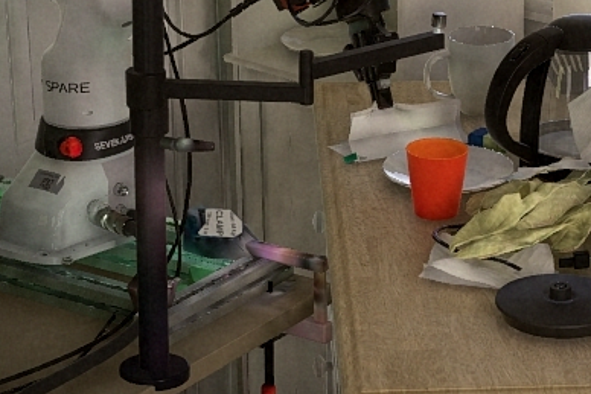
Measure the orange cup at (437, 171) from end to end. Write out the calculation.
Real size: about 10.8 cm
Edge pixels: (437, 138), (437, 220)
Size in pixels = 220 - 138 = 82 px
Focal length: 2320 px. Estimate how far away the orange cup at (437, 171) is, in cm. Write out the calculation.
Depth = focal length * real size / size in pixels = 2320 * 10.8 / 82 = 305.6 cm
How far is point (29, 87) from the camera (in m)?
3.666
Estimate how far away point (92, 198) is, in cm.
283.2
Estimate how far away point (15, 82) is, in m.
3.648
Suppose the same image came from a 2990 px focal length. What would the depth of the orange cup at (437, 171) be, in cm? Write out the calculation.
Depth = focal length * real size / size in pixels = 2990 * 10.8 / 82 = 393.8 cm
